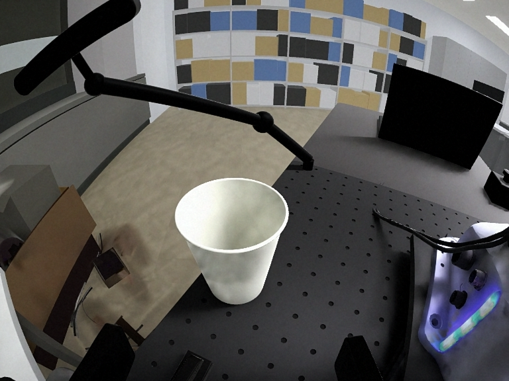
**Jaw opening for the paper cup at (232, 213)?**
around 3.3 inches

